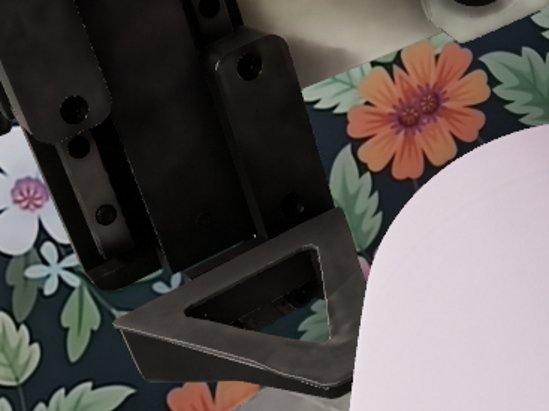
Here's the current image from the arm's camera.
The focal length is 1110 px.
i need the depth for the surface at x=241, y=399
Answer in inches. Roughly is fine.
It's roughly 32 in from the lens.
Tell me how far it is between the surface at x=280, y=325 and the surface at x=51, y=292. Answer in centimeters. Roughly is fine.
The distance is about 17 cm.
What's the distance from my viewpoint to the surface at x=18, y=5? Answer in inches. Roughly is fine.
Somewhere near 10 in.
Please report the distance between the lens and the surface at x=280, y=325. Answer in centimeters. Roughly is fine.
It's roughly 81 cm from the lens.
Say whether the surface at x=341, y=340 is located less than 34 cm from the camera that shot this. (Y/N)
Y
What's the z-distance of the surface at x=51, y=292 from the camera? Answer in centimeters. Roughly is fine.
Roughly 76 cm.
